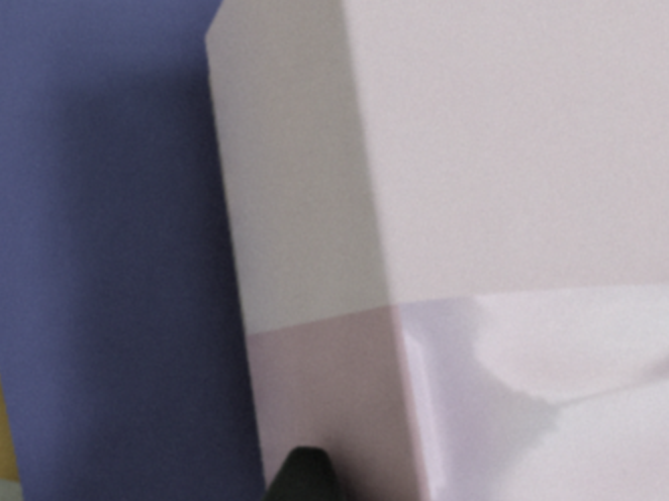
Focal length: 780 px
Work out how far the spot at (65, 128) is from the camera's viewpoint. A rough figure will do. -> That's 15 cm.
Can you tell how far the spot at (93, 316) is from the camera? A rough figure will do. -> I'd say 15 cm.
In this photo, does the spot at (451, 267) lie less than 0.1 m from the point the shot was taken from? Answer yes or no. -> yes
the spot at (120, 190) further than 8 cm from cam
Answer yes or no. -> yes
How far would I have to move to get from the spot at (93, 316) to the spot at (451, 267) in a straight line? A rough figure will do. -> approx 9 cm
